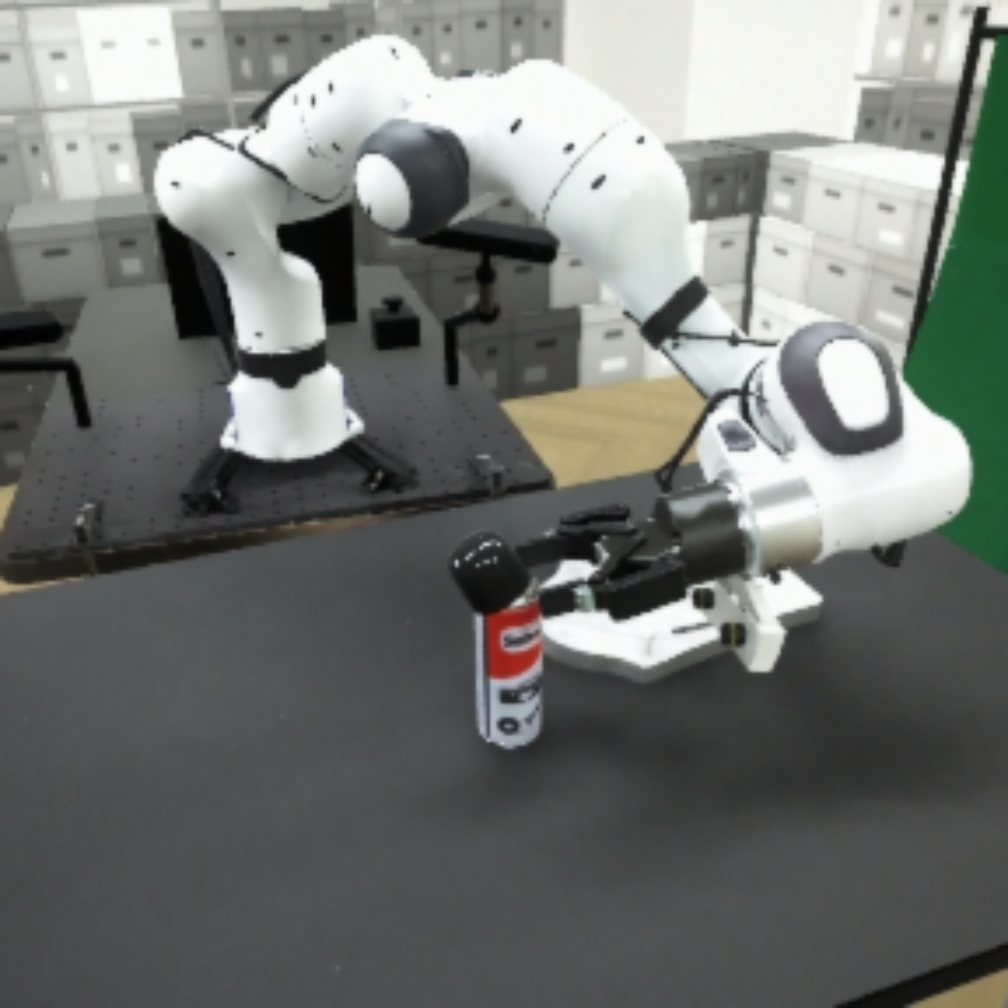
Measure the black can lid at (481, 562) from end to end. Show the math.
Actual size ≈ 6.1 cm
Edge pixels: (465, 538), (510, 605)
Size in pixels = √((510 - 465)² + (605 - 538)²) = 81 px
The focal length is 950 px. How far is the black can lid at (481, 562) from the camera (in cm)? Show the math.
Distance = focal length · actual size / size in pixels = 950 · 6.1 / 81 = 71.5 cm
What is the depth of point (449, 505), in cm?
118.1
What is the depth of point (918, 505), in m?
0.699
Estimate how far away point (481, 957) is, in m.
0.615
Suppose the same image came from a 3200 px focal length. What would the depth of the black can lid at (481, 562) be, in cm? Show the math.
Distance = focal length · actual size / size in pixels = 3200 · 6.1 / 81 = 241.0 cm
